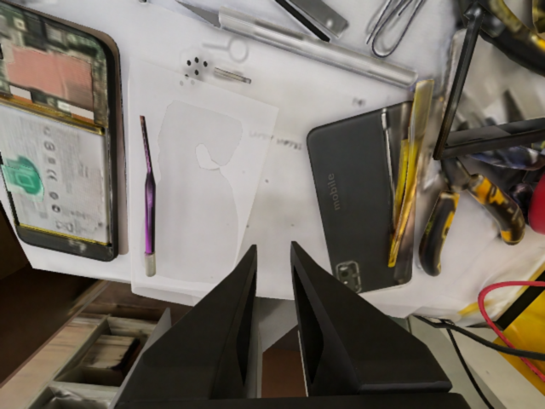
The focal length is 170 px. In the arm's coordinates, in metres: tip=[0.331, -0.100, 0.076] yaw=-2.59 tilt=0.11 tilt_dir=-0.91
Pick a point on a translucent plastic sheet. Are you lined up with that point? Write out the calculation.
Translucent plastic sheet: pixel (214, 134)
Spot straight below the gripper: (272, 222)
Gap right in the image ≈ -0.038 m
Gap up in the image ≈ 0.070 m
Image right, in the arm's axes = (cos(yaw), sin(yaw)) = (cos(-2.59), sin(-2.59)) = (-0.852, -0.524)
Image up, in the arm's axes = (-sin(yaw), cos(yaw)) = (0.524, -0.852)
Move = gap right · image right + gap up · image up = -0.038 · (-0.852, -0.524) + 0.070 · (0.524, -0.852) = (0.069, -0.040) m
Goal = tip + move = (0.331, -0.100) + (0.069, -0.040) = (0.400, -0.140) m
Distance to move = √(0.069² + (-0.040)²) = 0.080 m
Lined up (within 0.02 m)? 0.080 ≥ 0.02, so no
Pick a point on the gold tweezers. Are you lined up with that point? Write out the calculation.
Gold tweezers: pixel (425, 93)
Spot straight below the gripper: (272, 222)
Gap right in the image ≈ 0.091 m
Gap up in the image ≈ 0.093 m
Image right, in the arm's axes = (cos(yaw), sin(yaw)) = (cos(-2.59), sin(-2.59)) = (-0.852, -0.524)
Image up, in the arm's axes = (-sin(yaw), cos(yaw)) = (0.524, -0.852)
Move = gap right · image right + gap up · image up = 0.091 · (-0.852, -0.524) + 0.093 · (0.524, -0.852) = (-0.029, -0.127) m
Goal = tip + move = (0.331, -0.100) + (-0.029, -0.127) = (0.302, -0.227) m
Distance to move = √((-0.029)² + (-0.127)²) = 0.130 m
Lined up (within 0.02 m)? 0.130 ≥ 0.02, so no
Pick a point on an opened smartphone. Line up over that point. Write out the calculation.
Opened smartphone: pixel (44, 152)
Spot straight below the gripper: (272, 222)
Gap right in the image ≈ -0.154 m
Gap up in the image ≈ 0.058 m
Image right, in the arm's axes = (cos(yaw), sin(yaw)) = (cos(-2.59), sin(-2.59)) = (-0.852, -0.524)
Image up, in the arm's axes = (-sin(yaw), cos(yaw)) = (0.524, -0.852)
Move = gap right · image right + gap up · image up = -0.154 · (-0.852, -0.524) + 0.058 · (0.524, -0.852) = (0.162, 0.031) m
Goal = tip + move = (0.331, -0.100) + (0.162, 0.031) = (0.493, -0.069) m
Distance to move = √(0.162² + 0.031²) = 0.165 m
Lined up already (within 0.02 m)? 0.165 ≥ 0.02, so no
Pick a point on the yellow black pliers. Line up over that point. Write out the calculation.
Yellow black pliers: pixel (457, 172)
Spot straight below the gripper: (272, 222)
Gap right in the image ≈ 0.134 m
Gap up in the image ≈ 0.044 m
Image right, in the arm's axes = (cos(yaw), sin(yaw)) = (cos(-2.59), sin(-2.59)) = (-0.852, -0.524)
Image up, in the arm's axes = (-sin(yaw), cos(yaw)) = (0.524, -0.852)
Move = gap right · image right + gap up · image up = 0.134 · (-0.852, -0.524) + 0.044 · (0.524, -0.852) = (-0.091, -0.108) m
Goal = tip + move = (0.331, -0.100) + (-0.091, -0.108) = (0.240, -0.208) m
Distance to move = √((-0.091)² + (-0.108)²) = 0.141 m
Lined up already (within 0.02 m)? 0.141 ≥ 0.02, so no
